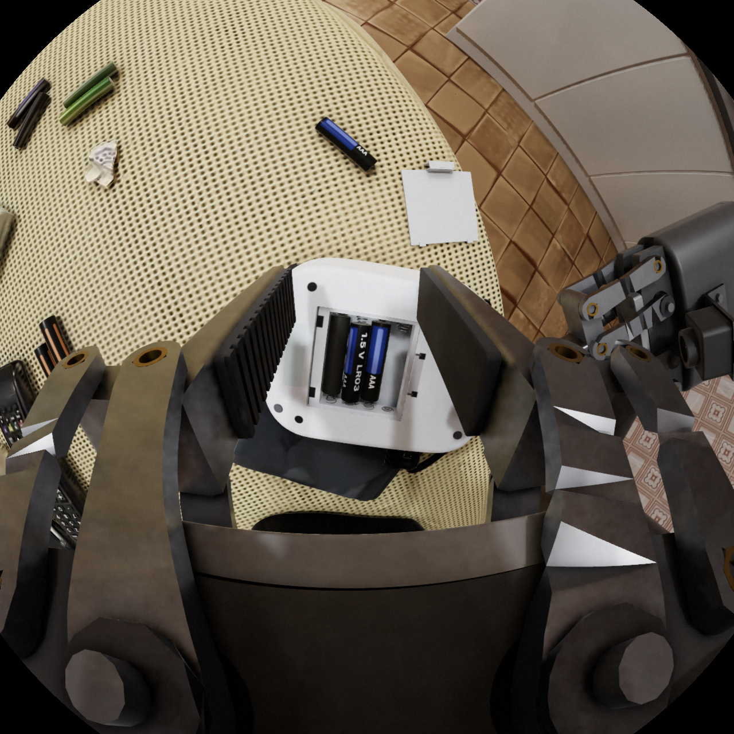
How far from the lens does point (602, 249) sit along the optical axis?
128.5 centimetres

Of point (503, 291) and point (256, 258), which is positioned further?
point (503, 291)

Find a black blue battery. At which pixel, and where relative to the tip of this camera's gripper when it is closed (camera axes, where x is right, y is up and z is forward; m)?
(349,148), offset (-0.006, 0.101, 0.041)

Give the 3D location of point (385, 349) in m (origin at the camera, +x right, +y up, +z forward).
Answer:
(0.009, 0.009, 0.161)

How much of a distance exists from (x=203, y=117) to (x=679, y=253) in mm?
264

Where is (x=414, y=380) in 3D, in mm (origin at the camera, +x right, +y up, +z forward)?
(24, -7, 160)

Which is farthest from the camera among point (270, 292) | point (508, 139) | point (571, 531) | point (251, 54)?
point (508, 139)

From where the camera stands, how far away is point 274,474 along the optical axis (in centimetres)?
20.5

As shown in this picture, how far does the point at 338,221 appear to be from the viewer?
0.577ft

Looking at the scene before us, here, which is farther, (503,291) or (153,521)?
(503,291)

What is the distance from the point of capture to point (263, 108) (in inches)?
5.40

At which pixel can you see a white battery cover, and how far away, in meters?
(451, 211), 0.190 meters

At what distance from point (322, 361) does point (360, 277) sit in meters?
0.048

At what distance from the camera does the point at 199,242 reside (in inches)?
6.13

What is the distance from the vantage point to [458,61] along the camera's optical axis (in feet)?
2.591

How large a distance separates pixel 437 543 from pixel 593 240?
72.28 inches

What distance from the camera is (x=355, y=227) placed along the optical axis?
0.591ft

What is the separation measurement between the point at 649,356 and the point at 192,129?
22.9cm

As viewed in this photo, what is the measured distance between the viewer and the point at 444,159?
0.179 m
